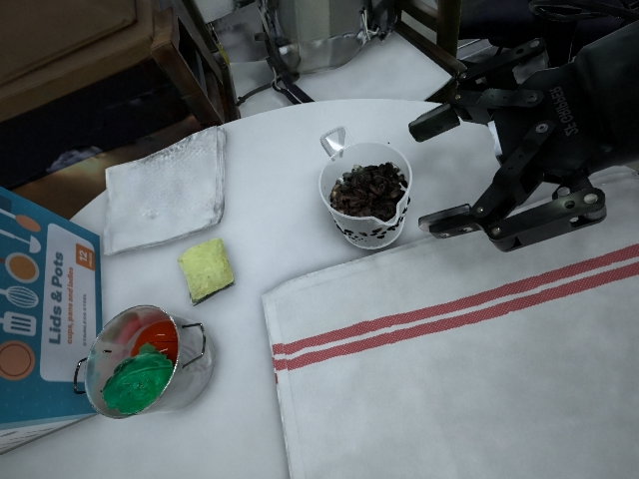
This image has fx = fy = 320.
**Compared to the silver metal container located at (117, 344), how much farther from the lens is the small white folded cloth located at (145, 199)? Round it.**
Roughly 11 cm farther from the camera.

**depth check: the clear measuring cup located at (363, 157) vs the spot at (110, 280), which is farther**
That would be the spot at (110, 280).

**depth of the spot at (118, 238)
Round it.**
About 42 cm from the camera.

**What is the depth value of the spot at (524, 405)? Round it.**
Depth: 26 cm.

